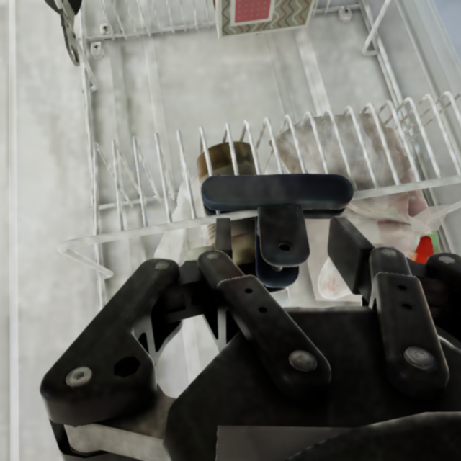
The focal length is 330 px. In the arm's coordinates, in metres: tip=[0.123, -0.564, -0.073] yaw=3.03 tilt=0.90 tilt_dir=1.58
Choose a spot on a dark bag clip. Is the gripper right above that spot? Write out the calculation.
Dark bag clip: pixel (276, 196)
Going straight down, the gripper lands at: (274, 216)
Gap right in the picture ≈ 0.005 m
Gap up in the picture ≈ -0.005 m (measured parallel to the ground, though from here the point appears above the landing spot)
Picture right, in the arm's axes = (cos(yaw), sin(yaw)) = (cos(3.03), sin(3.03)) = (-0.994, 0.111)
Picture up, in the arm's axes = (-sin(yaw), cos(yaw)) = (-0.111, -0.994)
Move = gap right × picture right + gap up × picture up = 0.005 × (-0.994, 0.111) + (-0.005) × (-0.111, -0.994) = (-0.004, 0.006) m
New position = tip + move = (0.123, -0.564) + (-0.004, 0.006) = (0.119, -0.558) m
Length of the move = √((-0.004)² + 0.006²) = 0.007 m
Lined up (within 0.02 m)? 0.007 < 0.02, so yes
